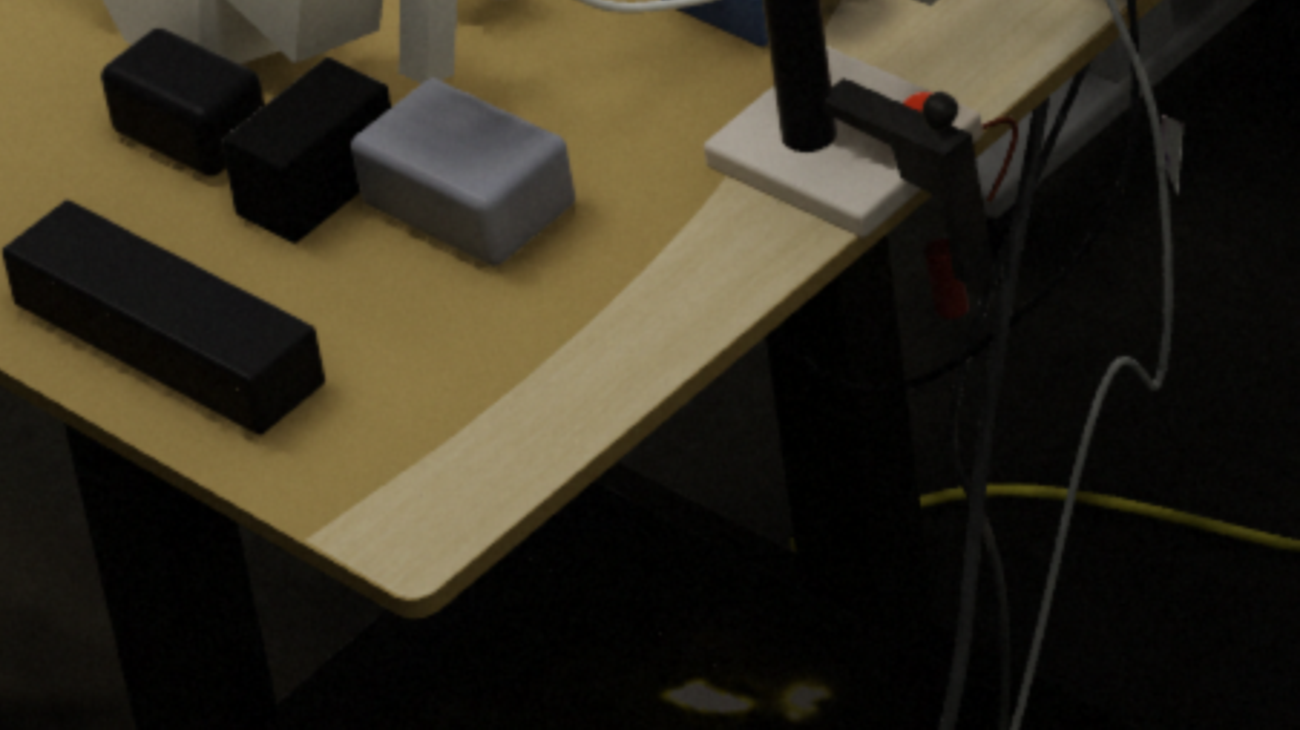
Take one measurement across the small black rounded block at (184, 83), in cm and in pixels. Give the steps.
True size ≈ 7.3 cm
Endpoints: (151, 149), (203, 46)
Size in the image = √((203 − 151)² + (149 − 46)²) = 115 px
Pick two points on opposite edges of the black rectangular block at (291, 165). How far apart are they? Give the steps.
True size ≈ 12.2 cm
Endpoints: (235, 210), (388, 88)
Size in the image = √((388 − 235)² + (210 − 88)²) = 196 px
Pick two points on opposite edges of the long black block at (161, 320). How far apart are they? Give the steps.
True size ≈ 7.3 cm
Endpoints: (135, 369), (192, 263)
Size in the image = √((192 − 135)² + (369 − 263)²) = 120 px
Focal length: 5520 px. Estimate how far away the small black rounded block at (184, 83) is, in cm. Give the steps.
Distance from the camera = focal length × true size / size in the image = 5520 × 7.3 / 115 = 350.4 cm
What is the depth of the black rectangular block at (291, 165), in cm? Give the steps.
Distance from the camera = focal length × true size / size in the image = 5520 × 12.2 / 196 = 343.6 cm
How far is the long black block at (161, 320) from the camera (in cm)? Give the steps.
Distance from the camera = focal length × true size / size in the image = 5520 × 7.3 / 120 = 335.8 cm
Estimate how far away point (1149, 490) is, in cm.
435.5
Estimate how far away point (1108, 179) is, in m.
4.673
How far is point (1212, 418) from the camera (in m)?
4.413
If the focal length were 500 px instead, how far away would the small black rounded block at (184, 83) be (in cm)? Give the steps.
Distance from the camera = focal length × true size / size in the image = 500 × 7.3 / 115 = 31.7 cm
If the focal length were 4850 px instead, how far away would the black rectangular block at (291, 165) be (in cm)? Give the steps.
Distance from the camera = focal length × true size / size in the image = 4850 × 12.2 / 196 = 301.9 cm
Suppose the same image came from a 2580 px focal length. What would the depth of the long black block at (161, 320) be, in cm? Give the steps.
Distance from the camera = focal length × true size / size in the image = 2580 × 7.3 / 120 = 156.9 cm
